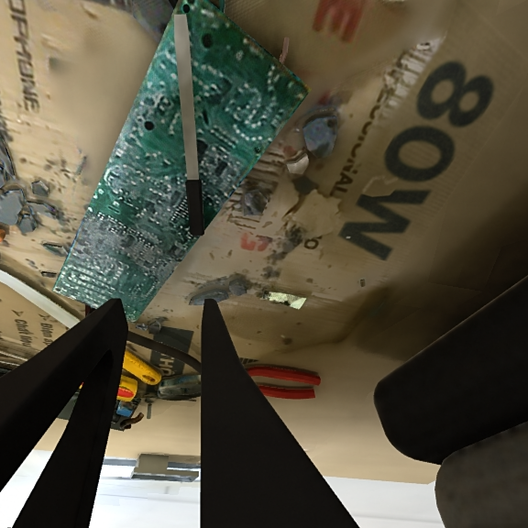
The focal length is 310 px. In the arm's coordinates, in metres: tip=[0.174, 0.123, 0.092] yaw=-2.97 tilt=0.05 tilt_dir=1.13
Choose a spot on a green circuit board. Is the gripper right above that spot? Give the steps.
Green circuit board: pixel (244, 112)
Going straight down, the gripper lands at: (195, 176)
Error right in the picture ≈ 0.027 m
Error up in the picture ≈ 0.032 m
Picture right, in the arm's axes = (cos(yaw), sin(yaw)) = (cos(-2.97), sin(-2.97)) = (-0.985, -0.171)
Picture up, in the arm's axes = (-sin(yaw), cos(yaw)) = (0.171, -0.985)
Move = error right * picture right + error up * picture up = 0.027 * (-0.985, -0.171) + 0.032 * (0.171, -0.985) = (-0.021, -0.036) m
Goal = tip + move = (0.174, 0.123) + (-0.021, -0.036) = (0.153, 0.087) m
Length of the move = sqrt((-0.021)^2 + (-0.036)^2) = 0.042 m
Lined up (within 0.02 m)? 0.042 >= 0.02, so no
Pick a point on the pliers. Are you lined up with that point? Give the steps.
Pliers: pixel (167, 391)
Going straight down, the gripper lands at: (195, 176)
Error right in the picture ≈ -0.051 m
Error up in the picture ≈ -0.286 m
Picture right, in the arm's axes = (cos(yaw), sin(yaw)) = (cos(-2.97), sin(-2.97)) = (-0.985, -0.171)
Picture up, in the arm's axes = (-sin(yaw), cos(yaw)) = (0.171, -0.985)
Move = error right * picture right + error up * picture up = -0.051 * (-0.985, -0.171) + (-0.286) * (0.171, -0.985) = (0.001, 0.290) m
Goal = tip + move = (0.174, 0.123) + (0.001, 0.290) = (0.175, 0.413) m
Length of the move = sqrt(0.001^2 + 0.290^2) = 0.290 m
Lined up (within 0.02 m)? 0.290 >= 0.02, so no
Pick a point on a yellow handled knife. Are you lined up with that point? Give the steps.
Yellow handled knife: pixel (49, 307)
Going straight down, the gripper lands at: (195, 176)
Error right in the picture ≈ -0.149 m
Error up in the picture ≈ -0.145 m
Picture right, in the arm's axes = (cos(yaw), sin(yaw)) = (cos(-2.97), sin(-2.97)) = (-0.985, -0.171)
Picture up, in the arm's axes = (-sin(yaw), cos(yaw)) = (0.171, -0.985)
Move = error right * picture right + error up * picture up = -0.149 * (-0.985, -0.171) + (-0.145) * (0.171, -0.985) = (0.122, 0.168) m
Goal = tip + move = (0.174, 0.123) + (0.122, 0.168) = (0.296, 0.291) m
Length of the move = sqrt(0.122^2 + 0.168^2) = 0.208 m
Lined up (within 0.02 m)? 0.208 >= 0.02, so no
